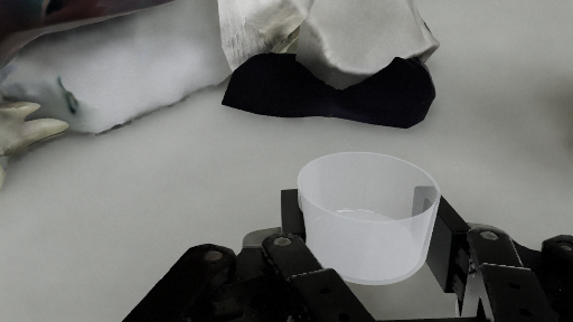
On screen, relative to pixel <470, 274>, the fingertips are higher.
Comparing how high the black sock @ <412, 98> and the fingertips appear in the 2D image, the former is higher.
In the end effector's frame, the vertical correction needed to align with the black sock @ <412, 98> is 1.7 cm up.
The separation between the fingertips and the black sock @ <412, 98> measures 13.6 cm.
